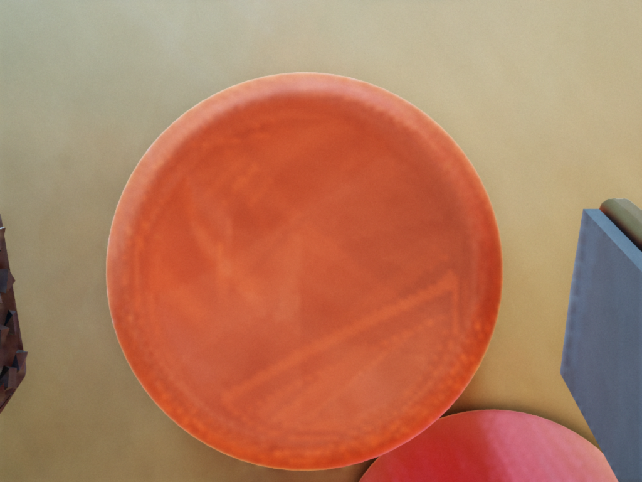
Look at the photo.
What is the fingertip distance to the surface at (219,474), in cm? 9.7cm
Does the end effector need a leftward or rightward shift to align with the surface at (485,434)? right
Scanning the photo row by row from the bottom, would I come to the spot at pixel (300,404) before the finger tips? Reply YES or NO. YES
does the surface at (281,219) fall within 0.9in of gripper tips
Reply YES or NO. YES
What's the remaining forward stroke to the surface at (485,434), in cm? 4.5cm
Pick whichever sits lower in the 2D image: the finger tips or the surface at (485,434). the surface at (485,434)
